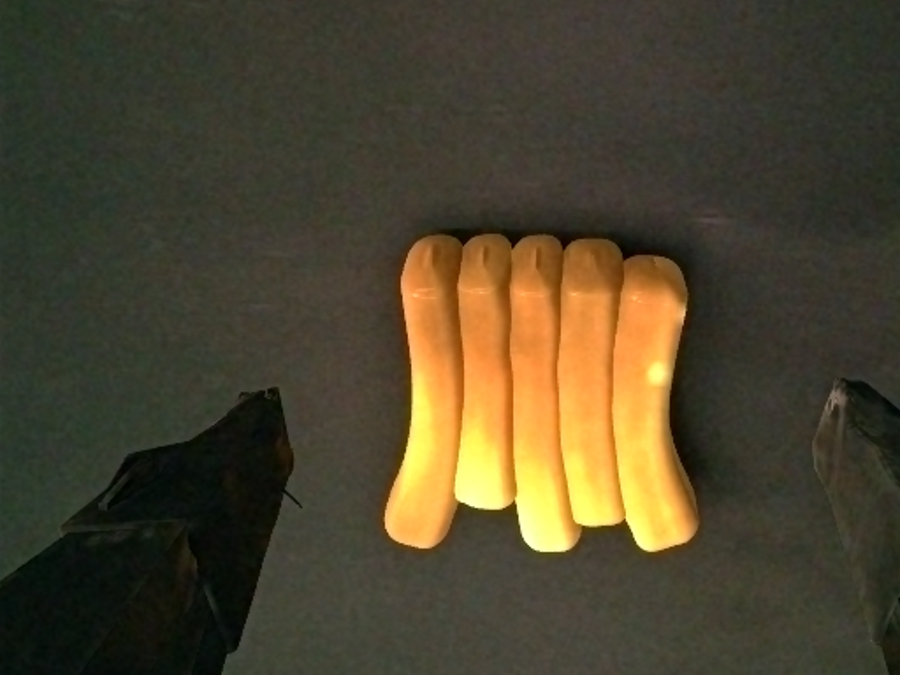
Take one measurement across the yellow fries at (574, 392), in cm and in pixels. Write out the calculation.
Real size ~ 4.0 cm
Edge pixels: (413, 392), (669, 392)
Size in pixels = 669 - 413 = 256 px
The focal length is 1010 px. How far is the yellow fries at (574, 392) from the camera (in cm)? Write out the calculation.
Distance from the camera = focal length * real size / size in pixels = 1010 * 4.0 / 256 = 15.8 cm
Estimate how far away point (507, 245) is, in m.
0.151
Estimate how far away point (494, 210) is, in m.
0.153
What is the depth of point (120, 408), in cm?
17.8
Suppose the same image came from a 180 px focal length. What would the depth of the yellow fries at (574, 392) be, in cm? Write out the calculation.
Distance from the camera = focal length * real size / size in pixels = 180 * 4.0 / 256 = 2.8 cm
